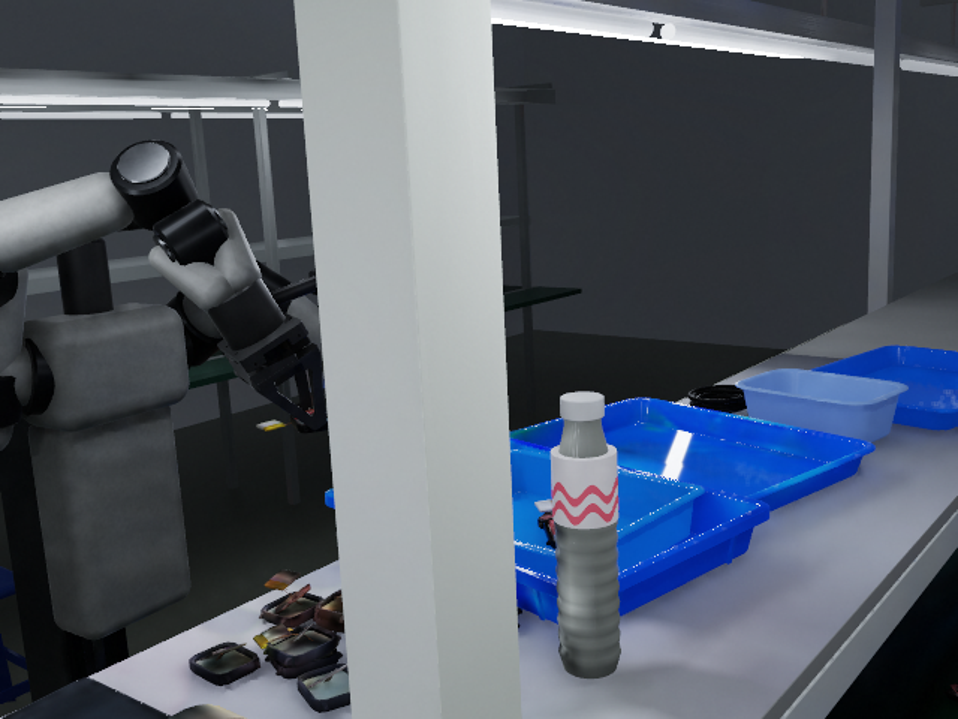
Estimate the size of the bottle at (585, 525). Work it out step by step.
True size ≈ 17.1 cm
Endpoints: (583, 421), (588, 678)
Size in the image = √((588 - 583)² + (678 - 421)²) = 257 px
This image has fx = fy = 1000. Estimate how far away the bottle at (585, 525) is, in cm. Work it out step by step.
Distance from the camera = focal length · true size / size in the image = 1000 · 17.1 / 257 = 66.5 cm
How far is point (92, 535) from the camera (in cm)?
125.3
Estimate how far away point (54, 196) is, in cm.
87.1
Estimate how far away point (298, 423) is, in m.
0.937
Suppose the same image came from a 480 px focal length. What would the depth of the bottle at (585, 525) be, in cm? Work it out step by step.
Distance from the camera = focal length · true size / size in the image = 480 · 17.1 / 257 = 31.9 cm
